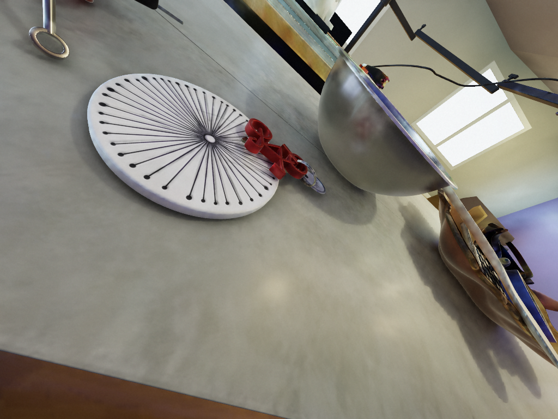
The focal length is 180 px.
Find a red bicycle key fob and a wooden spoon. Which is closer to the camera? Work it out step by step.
Red bicycle key fob: at (279, 169), depth ~ 12.3 cm
Wooden spoon: at (531, 323), depth ~ 18.0 cm
Compare the depths: 12.3 < 18.0
Closer: red bicycle key fob
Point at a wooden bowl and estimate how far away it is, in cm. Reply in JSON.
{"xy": [499, 309], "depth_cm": 21.9}
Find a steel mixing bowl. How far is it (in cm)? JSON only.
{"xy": [363, 120], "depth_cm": 15.1}
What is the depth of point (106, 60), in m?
0.106
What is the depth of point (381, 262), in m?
0.176
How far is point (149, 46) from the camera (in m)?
0.135
